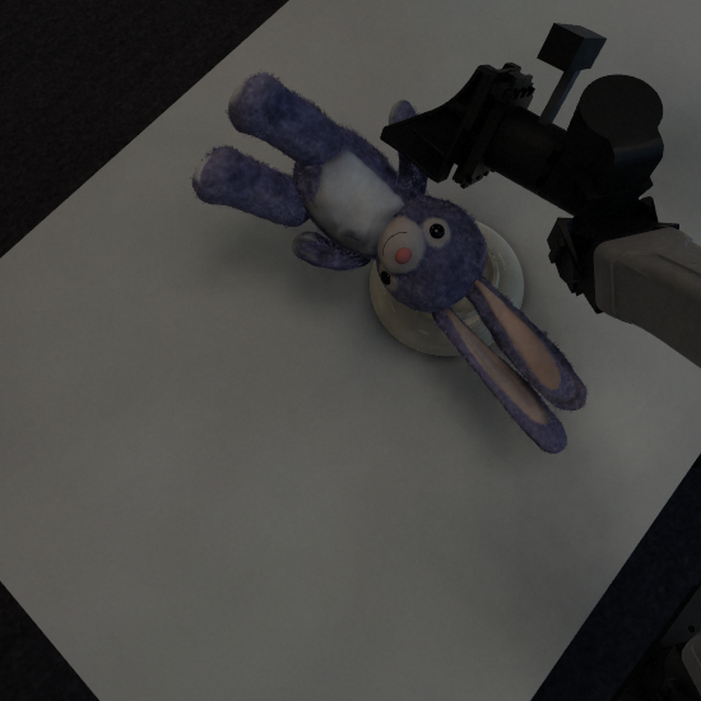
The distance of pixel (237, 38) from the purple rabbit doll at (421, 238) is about 1.65 m.
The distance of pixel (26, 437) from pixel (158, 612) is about 0.26 m.
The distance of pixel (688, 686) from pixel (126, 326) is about 0.66 m.
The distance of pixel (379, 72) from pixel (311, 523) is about 0.61 m.
